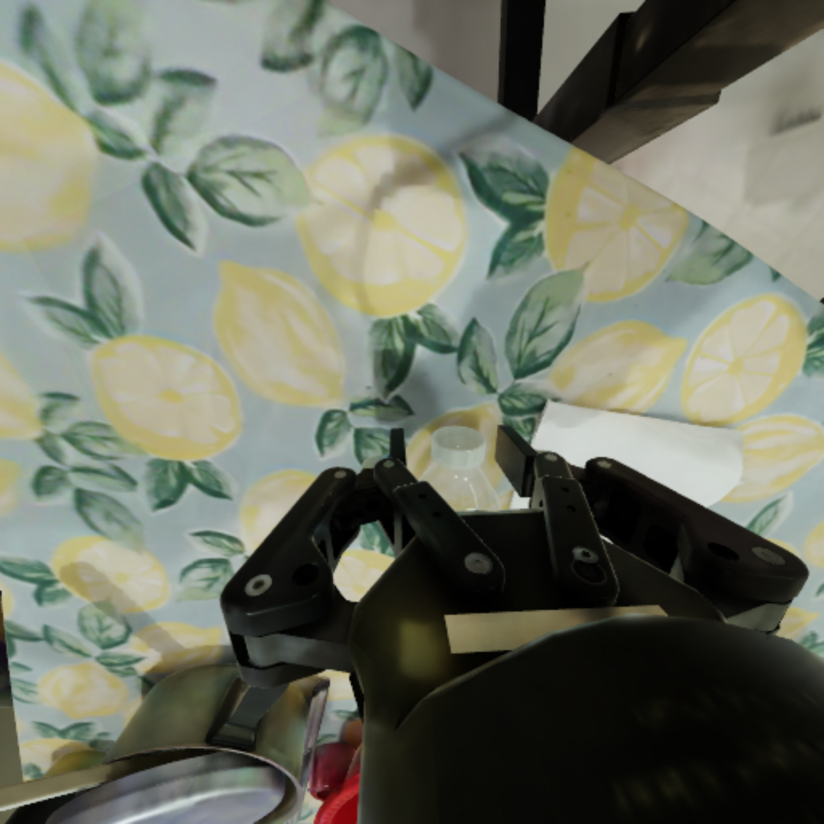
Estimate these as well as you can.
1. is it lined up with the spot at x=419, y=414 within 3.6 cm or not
yes
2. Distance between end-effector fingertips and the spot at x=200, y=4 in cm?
20.5 cm
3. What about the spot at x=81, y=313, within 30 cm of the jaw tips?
yes
